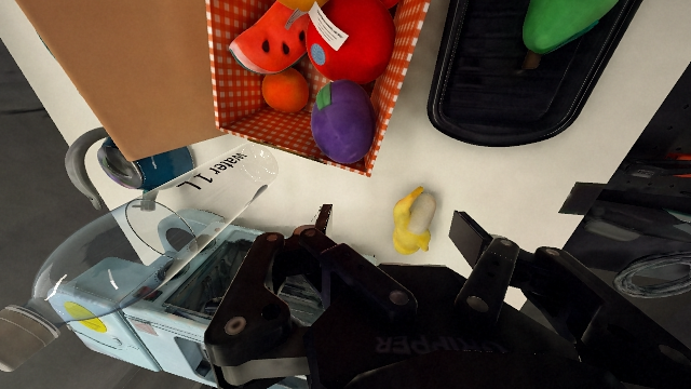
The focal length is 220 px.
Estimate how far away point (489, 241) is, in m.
0.12
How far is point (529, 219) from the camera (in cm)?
32.9
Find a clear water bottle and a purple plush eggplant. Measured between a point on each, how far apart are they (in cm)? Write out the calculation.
Clear water bottle: pixel (202, 196), depth ≈ 22.8 cm
Purple plush eggplant: pixel (340, 132), depth ≈ 20.4 cm
Difference in the image plane ≈ 15.6 cm
Depth difference = 22.8 - 20.4 = 2.4 cm
Distance = √(difference in the image plane² + depth difference²) = √(15.6² + 2.4²) = 15.8 cm
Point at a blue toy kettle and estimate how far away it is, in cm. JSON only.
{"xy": [70, 162], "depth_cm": 28.3}
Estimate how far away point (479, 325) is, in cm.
6.6
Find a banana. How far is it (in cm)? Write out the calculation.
Pixel: (414, 236)
Opposite edges: (394, 220), (431, 220)
Apparent size = 431 - 394 = 37 px
True size ≈ 5.3 cm
Depth = focal length · true size / apparent size = 220 · 5.3 / 37 = 31.5 cm
